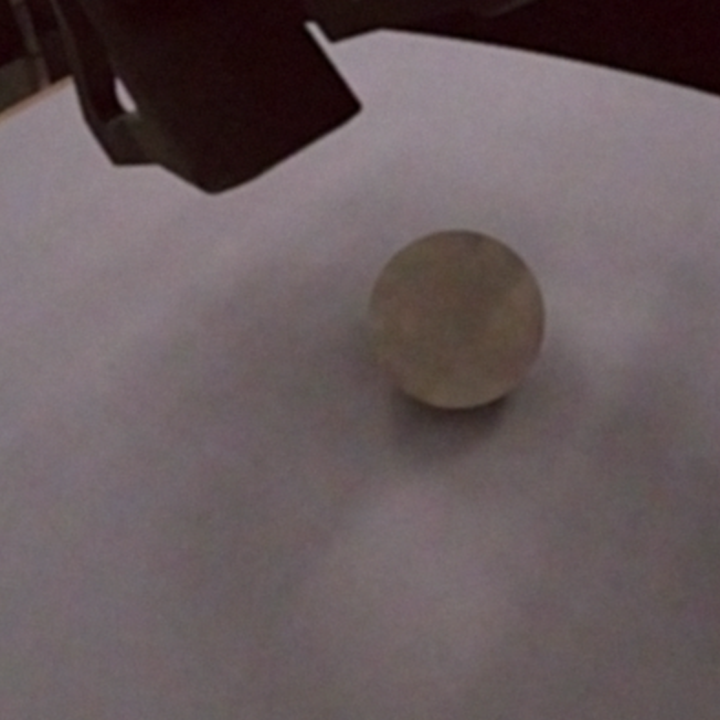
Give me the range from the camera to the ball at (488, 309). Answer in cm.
11.4 cm.
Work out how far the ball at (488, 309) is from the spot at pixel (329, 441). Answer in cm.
5.0 cm.
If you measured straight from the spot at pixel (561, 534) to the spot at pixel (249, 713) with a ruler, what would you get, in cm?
7.1 cm.
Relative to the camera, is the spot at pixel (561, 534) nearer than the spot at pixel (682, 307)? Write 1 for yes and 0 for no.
1
